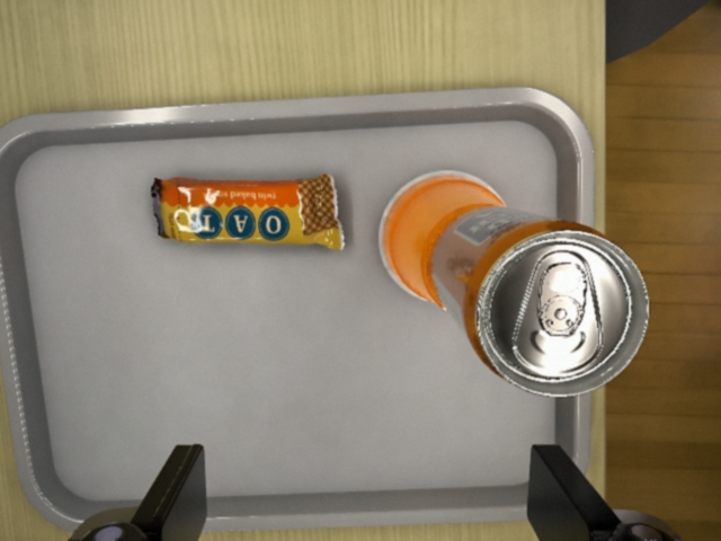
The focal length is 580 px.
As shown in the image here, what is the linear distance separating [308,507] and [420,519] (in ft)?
0.271

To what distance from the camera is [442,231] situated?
0.936 feet

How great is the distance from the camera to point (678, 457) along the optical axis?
1215mm

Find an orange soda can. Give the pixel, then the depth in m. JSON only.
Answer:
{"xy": [537, 318], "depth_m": 0.188}

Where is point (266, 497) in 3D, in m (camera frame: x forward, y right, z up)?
(0.436, -0.071, -0.170)

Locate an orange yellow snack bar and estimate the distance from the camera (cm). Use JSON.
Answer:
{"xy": [180, 204], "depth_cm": 37.6}

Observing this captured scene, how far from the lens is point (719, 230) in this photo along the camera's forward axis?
3.725 ft

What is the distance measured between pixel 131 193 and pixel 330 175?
0.456 feet

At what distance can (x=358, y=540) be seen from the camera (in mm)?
450

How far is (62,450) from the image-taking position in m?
0.431

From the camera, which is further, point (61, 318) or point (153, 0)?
point (61, 318)

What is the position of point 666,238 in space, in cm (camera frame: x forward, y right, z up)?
(113.6, 58.5, 6.1)

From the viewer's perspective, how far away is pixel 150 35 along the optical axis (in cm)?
38.8

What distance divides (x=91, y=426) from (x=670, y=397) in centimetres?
113.1

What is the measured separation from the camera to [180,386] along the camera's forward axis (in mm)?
424

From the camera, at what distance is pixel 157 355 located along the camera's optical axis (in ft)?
1.377

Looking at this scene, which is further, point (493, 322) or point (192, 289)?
point (192, 289)

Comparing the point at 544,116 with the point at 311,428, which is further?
the point at 311,428

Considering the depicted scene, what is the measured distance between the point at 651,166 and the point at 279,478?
974mm
